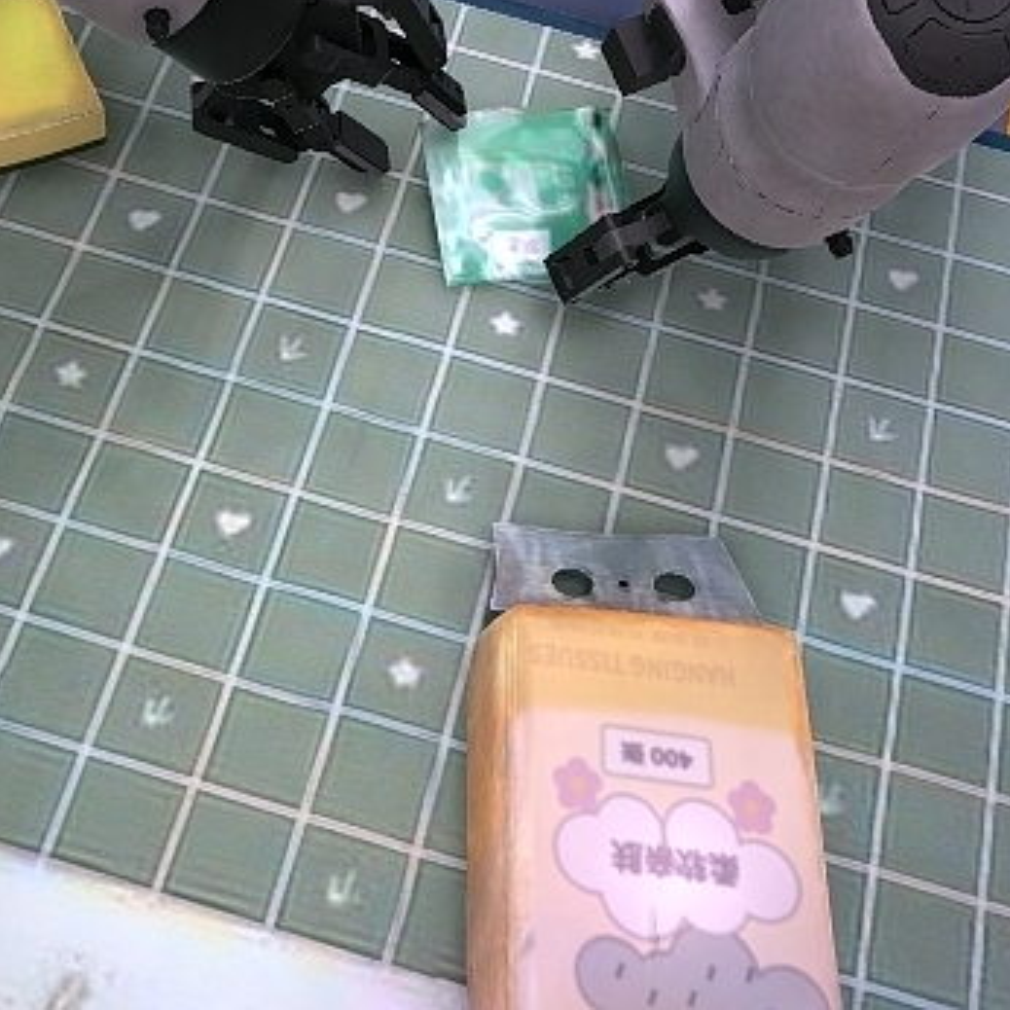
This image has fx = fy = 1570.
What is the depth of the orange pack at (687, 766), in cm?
64.2
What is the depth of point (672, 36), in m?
0.65
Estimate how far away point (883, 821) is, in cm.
68.9
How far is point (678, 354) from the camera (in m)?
0.80
